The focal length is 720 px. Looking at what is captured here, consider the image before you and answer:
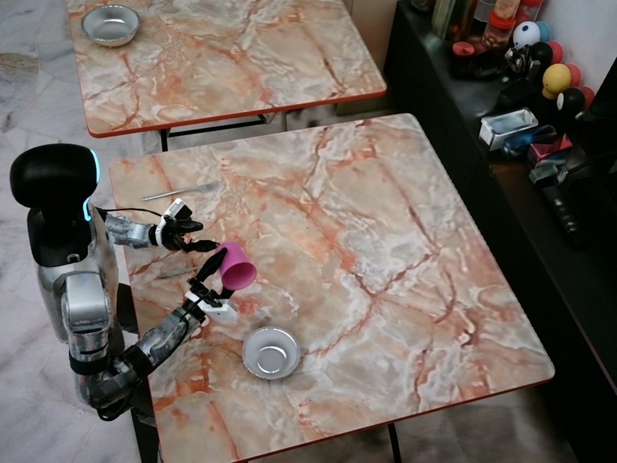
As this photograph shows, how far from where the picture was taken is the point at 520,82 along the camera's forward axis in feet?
7.806

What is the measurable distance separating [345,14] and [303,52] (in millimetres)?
248

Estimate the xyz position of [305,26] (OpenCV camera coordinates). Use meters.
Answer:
(-0.011, -0.659, 2.333)

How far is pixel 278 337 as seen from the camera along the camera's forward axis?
1602mm

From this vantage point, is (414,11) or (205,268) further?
(414,11)

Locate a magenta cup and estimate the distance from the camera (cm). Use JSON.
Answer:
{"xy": [243, 275], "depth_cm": 150.4}

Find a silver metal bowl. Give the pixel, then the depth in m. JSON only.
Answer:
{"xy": [99, 20], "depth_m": 2.253}

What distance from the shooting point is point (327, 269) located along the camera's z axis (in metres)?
1.752

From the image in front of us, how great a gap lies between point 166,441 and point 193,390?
0.121 m

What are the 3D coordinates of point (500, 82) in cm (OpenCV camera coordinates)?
(65.8, -51.1, 248.2)

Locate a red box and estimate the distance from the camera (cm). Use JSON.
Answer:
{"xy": [542, 154], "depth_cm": 218.7}

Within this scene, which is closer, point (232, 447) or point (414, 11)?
point (232, 447)

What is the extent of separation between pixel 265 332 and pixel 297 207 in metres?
0.400

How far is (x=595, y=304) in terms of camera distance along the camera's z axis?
1953mm

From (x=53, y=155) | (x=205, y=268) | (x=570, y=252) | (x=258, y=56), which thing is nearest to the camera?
(x=53, y=155)

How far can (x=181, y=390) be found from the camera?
5.035 ft

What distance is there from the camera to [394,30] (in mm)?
2803

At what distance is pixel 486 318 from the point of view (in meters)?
1.704

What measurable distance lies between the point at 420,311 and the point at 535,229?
595 mm

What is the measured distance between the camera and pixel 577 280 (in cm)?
199.9
